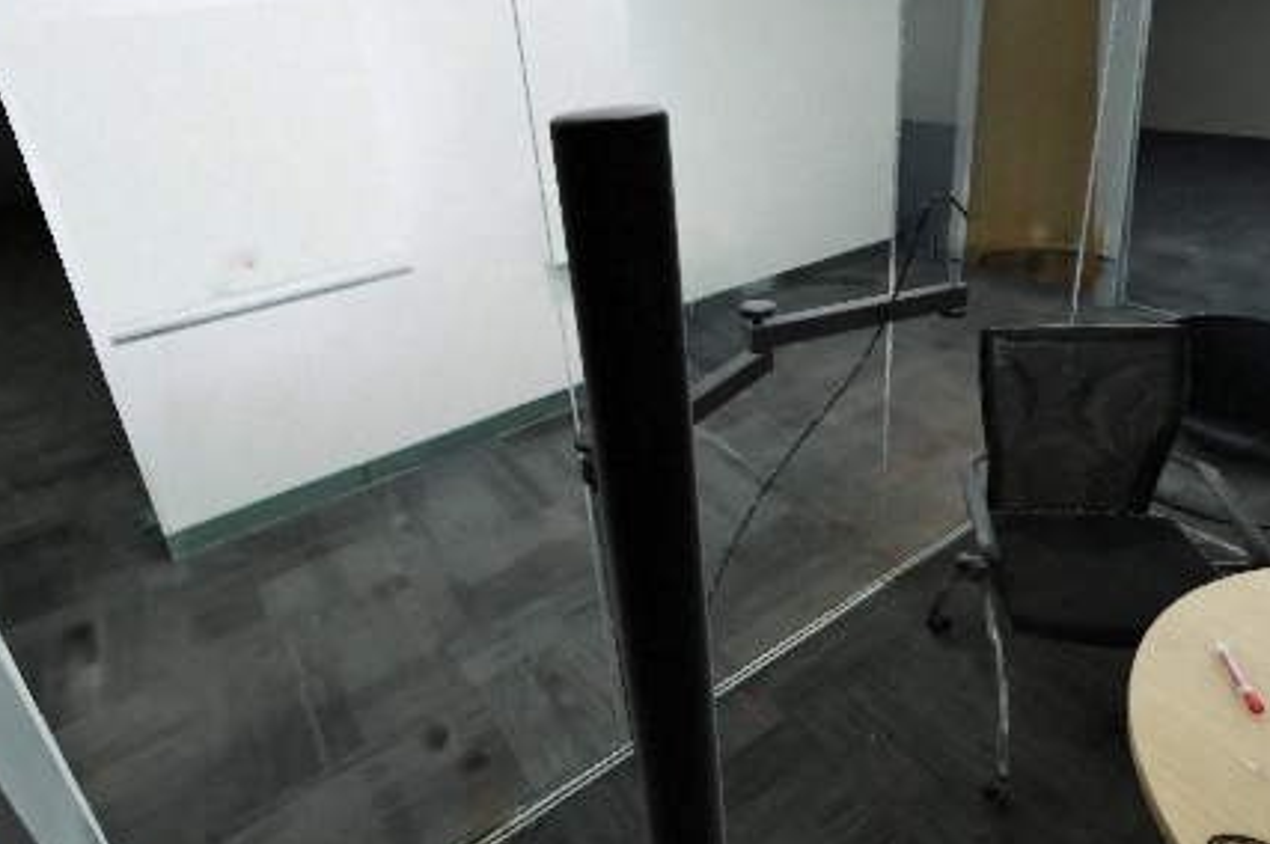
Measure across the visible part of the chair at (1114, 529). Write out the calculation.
Physical size ≈ 70.2 cm
Edges: (946, 583), (1233, 491)
Apparent size = √((1233 - 946)² + (583 - 491)²) = 301 px
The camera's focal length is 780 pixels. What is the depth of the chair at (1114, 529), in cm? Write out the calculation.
Depth = focal length × physical size / apparent size = 780 × 70.2 / 301 = 181.9 cm
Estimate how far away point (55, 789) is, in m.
1.142
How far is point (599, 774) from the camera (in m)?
1.878
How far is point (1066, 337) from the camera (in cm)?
186.8
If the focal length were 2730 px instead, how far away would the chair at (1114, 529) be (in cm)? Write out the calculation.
Depth = focal length × physical size / apparent size = 2730 × 70.2 / 301 = 636.7 cm
